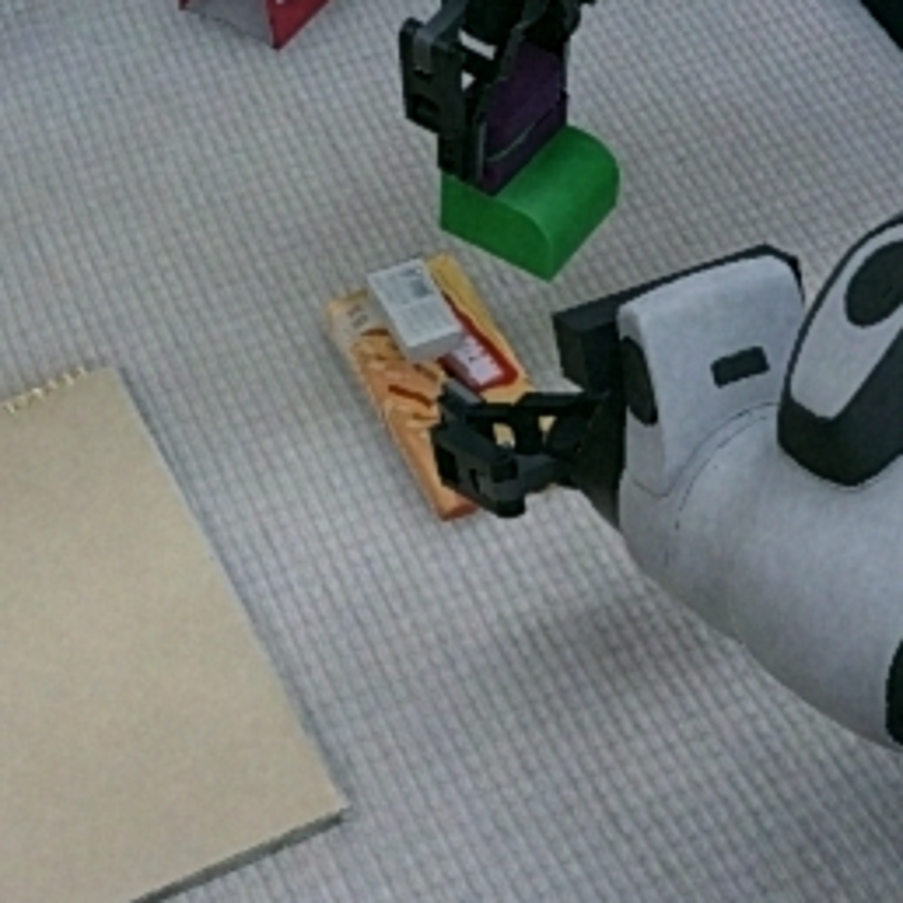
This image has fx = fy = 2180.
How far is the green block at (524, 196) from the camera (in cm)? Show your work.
Actual size ~ 6.4 cm
Edges: (496, 255), (556, 133)
Apparent size = sqrt((556 - 496)**2 + (255 - 133)**2) = 136 px
Distance = focal length * actual size / apparent size = 2180 * 6.4 / 136 = 102.6 cm
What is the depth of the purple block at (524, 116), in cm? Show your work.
Actual size ~ 7.2 cm
Edges: (486, 193), (555, 56)
Apparent size = sqrt((555 - 486)**2 + (193 - 56)**2) = 153 px
Distance = focal length * actual size / apparent size = 2180 * 7.2 / 153 = 102.6 cm
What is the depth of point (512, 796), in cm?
97.3
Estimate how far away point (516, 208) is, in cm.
100.5
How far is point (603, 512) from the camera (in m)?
0.837
